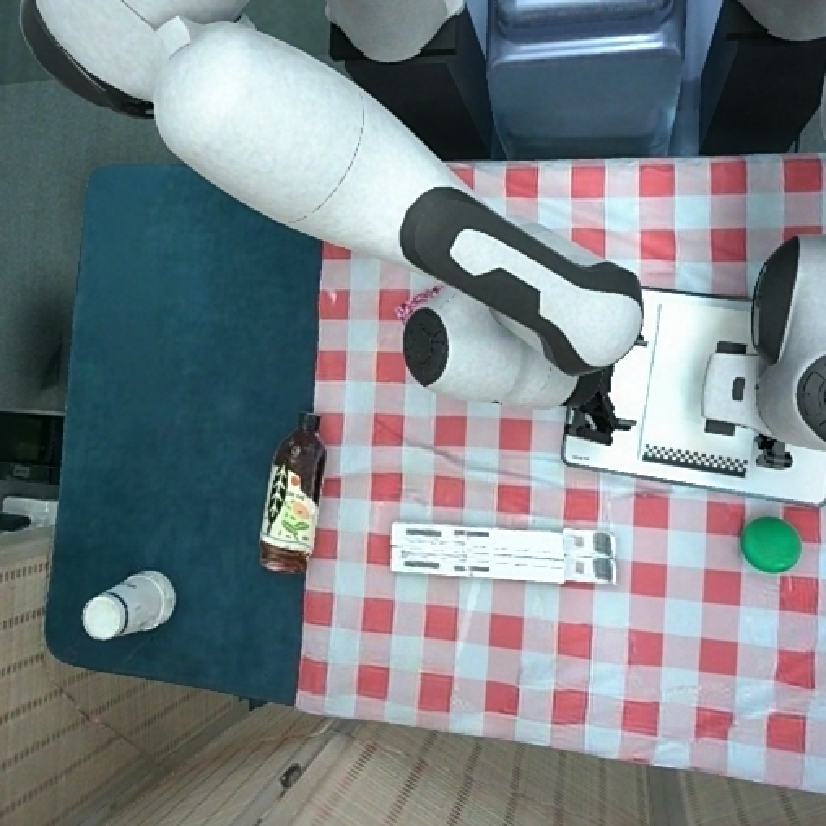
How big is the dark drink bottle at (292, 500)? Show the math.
Physical size ≈ 18.0 cm
Edge pixels: (281, 572), (304, 428)
Size in the image = √((304 - 281)² + (572 - 428)²) = 146 px
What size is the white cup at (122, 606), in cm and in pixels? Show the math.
Physical size ≈ 10.9 cm
Edge pixels: (83, 616), (167, 595)
Size in the image = √((167 - 83)² + (616 - 595)²) = 87 px
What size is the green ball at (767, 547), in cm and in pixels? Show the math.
Physical size ≈ 6.1 cm
Edge pixels: (751, 564), (790, 525)
Size in the image = √((790 - 751)² + (564 - 525)²) = 55 px
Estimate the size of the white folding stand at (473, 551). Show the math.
Physical size ≈ 27.4 cm
Edge pixels: (392, 548), (614, 558)
Size in the image = √((614 - 392)² + (558 - 548)²) = 222 px
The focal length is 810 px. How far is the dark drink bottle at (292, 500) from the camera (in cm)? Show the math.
Depth = focal length × physical size / size in the image = 810 × 18.0 / 146 = 99.9 cm
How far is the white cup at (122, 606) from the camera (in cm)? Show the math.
Depth = focal length × physical size / size in the image = 810 × 10.9 / 87 = 101.5 cm
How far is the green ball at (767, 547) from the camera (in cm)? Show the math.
Depth = focal length × physical size / size in the image = 810 × 6.1 / 55 = 89.8 cm
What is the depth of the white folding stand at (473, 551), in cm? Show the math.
Depth = focal length × physical size / size in the image = 810 × 27.4 / 222 = 100.0 cm
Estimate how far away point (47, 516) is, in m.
1.966
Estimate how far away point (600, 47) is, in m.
1.067
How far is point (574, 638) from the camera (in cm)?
98.8
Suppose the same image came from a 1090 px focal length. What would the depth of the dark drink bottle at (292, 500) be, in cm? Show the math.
Depth = focal length × physical size / size in the image = 1090 × 18.0 / 146 = 134.4 cm
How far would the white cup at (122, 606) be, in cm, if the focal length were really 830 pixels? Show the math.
Depth = focal length × physical size / size in the image = 830 × 10.9 / 87 = 104.0 cm
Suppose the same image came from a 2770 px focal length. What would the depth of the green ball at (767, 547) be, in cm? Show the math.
Depth = focal length × physical size / size in the image = 2770 × 6.1 / 55 = 307.2 cm
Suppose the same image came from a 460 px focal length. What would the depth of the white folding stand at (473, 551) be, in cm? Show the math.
Depth = focal length × physical size / size in the image = 460 × 27.4 / 222 = 56.8 cm
